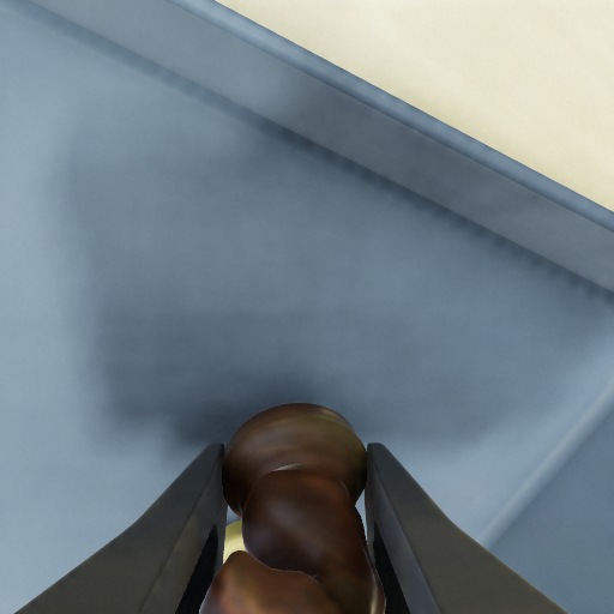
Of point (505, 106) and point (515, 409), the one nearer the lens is point (505, 106).
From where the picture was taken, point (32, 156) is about 4 inches away.
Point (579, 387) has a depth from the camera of 5 inches.
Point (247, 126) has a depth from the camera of 4 inches.
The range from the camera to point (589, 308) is 5 inches.
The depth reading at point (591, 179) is 5 inches.
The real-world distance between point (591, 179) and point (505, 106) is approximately 1 inch.
